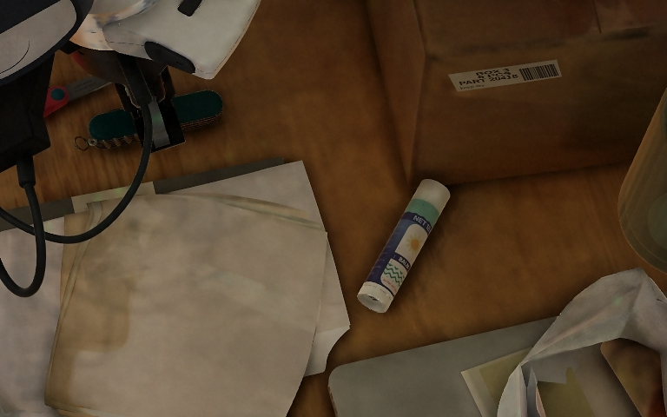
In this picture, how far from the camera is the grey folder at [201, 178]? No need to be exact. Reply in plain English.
That's 5 ft.
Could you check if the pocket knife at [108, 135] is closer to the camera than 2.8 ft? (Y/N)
N
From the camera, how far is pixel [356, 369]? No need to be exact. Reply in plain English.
Roughly 5 ft from the viewpoint.
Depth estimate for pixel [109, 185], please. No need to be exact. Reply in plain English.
Roughly 5 ft.
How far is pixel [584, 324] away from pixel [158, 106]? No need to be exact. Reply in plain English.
Best guess: 1 ft.
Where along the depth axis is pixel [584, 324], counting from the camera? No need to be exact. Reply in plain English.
5 ft, roughly.
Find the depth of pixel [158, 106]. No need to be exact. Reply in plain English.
The depth is 5 ft.
